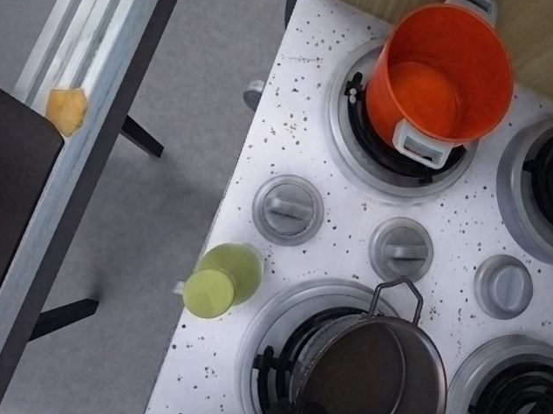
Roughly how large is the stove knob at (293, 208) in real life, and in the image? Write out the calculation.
Physical size: about 3.7 cm
Opposite edges: (261, 208), (314, 208)
Apparent size = 314 - 261 = 53 px
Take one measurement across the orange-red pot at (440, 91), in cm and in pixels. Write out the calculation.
Physical size: about 8.6 cm
Opposite edges: (385, 44), (509, 106)
Apparent size = sqrt((509 - 385)^2 + (106 - 44)^2) = 139 px
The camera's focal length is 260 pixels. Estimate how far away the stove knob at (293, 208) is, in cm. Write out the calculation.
Depth = focal length * physical size / apparent size = 260 * 3.7 / 53 = 18.2 cm
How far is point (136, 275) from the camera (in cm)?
73.2
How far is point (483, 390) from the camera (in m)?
0.20
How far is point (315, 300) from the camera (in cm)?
19.2
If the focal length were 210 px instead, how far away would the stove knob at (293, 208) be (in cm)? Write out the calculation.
Depth = focal length * physical size / apparent size = 210 * 3.7 / 53 = 14.7 cm
